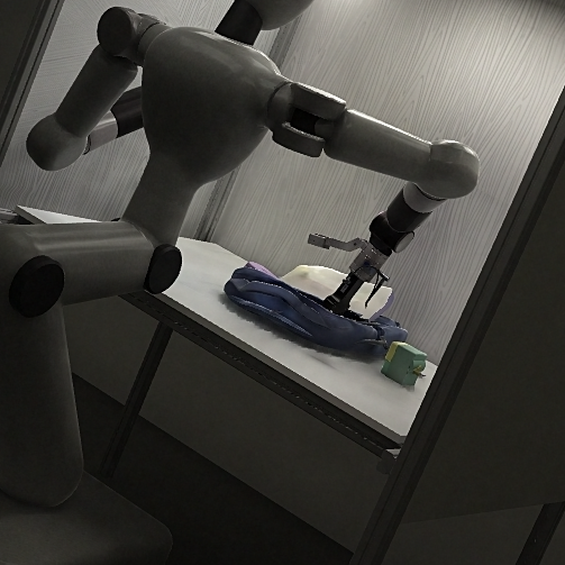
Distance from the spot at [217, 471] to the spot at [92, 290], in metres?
Close to 1.80 meters.

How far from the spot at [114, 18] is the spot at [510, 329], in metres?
The distance is about 1.01 meters.

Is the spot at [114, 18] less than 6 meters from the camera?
yes

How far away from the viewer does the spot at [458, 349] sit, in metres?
The camera is 2.11 meters from the spot at [458, 349].

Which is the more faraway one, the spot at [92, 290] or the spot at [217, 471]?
The spot at [217, 471] is further away.

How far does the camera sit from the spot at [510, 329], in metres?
That's 2.19 meters.

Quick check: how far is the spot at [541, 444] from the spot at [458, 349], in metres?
That's roughly 0.54 meters.

